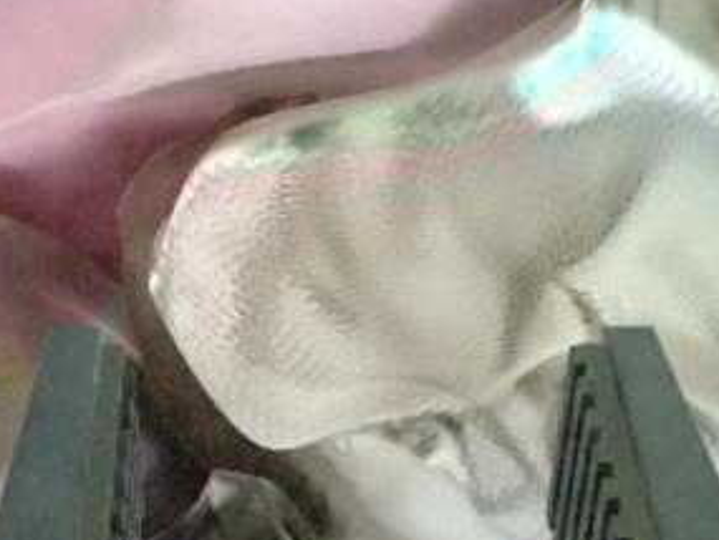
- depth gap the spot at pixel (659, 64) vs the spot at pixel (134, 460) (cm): 10.3
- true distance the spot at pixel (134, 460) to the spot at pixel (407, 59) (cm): 17.6
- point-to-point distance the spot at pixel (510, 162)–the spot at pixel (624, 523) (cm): 13.9
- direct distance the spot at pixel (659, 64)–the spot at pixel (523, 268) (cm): 4.1
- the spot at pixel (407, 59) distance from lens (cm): 31.1
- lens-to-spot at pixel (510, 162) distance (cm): 26.6
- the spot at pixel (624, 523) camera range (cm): 13.3
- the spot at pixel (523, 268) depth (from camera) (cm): 27.0
